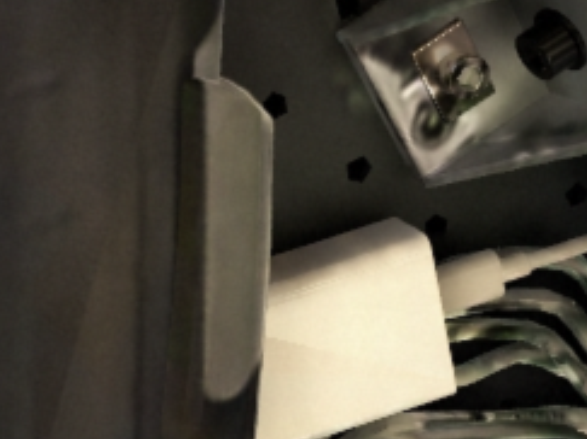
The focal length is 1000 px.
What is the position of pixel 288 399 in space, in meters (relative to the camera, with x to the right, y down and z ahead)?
(-0.001, 0.038, 0.211)

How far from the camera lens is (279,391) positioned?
8.28 inches

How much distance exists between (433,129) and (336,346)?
5.1 centimetres

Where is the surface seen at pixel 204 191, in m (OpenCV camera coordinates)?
(-0.014, -0.004, 0.162)

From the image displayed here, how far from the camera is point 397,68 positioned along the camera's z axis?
214 mm

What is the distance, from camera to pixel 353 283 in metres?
0.210

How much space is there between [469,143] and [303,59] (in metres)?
0.041

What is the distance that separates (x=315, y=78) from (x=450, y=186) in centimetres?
4.3

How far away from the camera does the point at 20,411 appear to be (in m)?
0.160

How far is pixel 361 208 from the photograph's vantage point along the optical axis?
0.753ft

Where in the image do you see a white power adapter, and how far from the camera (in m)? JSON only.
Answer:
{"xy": [380, 341], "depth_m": 0.215}

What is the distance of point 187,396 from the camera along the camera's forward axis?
0.553 ft

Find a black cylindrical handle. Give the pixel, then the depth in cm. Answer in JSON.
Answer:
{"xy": [73, 119], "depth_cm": 15.3}

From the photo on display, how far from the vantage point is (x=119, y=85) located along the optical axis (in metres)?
0.154

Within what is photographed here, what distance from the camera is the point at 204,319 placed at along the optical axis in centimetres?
16.7
